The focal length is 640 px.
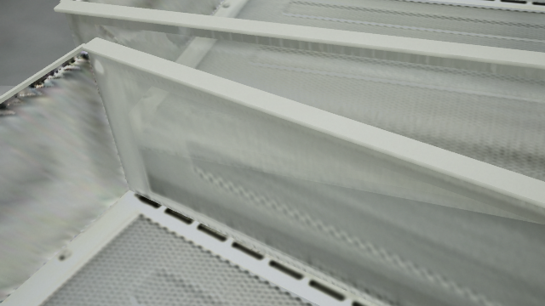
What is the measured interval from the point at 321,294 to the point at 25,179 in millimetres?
153

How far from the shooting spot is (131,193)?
0.375 meters

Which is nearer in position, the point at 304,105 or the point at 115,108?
the point at 304,105

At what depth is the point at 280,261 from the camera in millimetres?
327

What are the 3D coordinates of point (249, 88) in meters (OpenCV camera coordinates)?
(-0.010, -0.027, 0.273)

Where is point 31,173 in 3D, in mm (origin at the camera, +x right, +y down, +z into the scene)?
(-117, 10, 311)

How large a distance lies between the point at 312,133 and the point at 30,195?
0.149 m

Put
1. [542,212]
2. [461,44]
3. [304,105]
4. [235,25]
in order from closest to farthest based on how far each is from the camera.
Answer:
1. [542,212]
2. [304,105]
3. [461,44]
4. [235,25]

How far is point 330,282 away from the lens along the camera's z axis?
1.029ft

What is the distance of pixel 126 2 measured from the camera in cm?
41.1

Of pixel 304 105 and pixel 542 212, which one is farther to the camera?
pixel 304 105

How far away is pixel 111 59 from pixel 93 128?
50mm

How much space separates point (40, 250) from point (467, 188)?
0.220 metres

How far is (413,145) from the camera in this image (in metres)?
0.236

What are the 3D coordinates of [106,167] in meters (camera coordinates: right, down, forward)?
(-0.092, 0.008, 0.354)

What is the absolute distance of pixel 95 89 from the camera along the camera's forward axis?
0.329m

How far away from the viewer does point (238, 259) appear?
1.084 ft

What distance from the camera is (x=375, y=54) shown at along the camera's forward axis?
0.304m

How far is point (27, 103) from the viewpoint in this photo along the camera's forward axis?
0.969 ft

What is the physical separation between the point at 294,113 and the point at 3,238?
0.159m

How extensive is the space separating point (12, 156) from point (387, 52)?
0.182 metres

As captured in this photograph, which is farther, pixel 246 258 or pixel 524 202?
pixel 246 258

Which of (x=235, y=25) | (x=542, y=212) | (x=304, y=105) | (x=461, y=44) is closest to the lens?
(x=542, y=212)
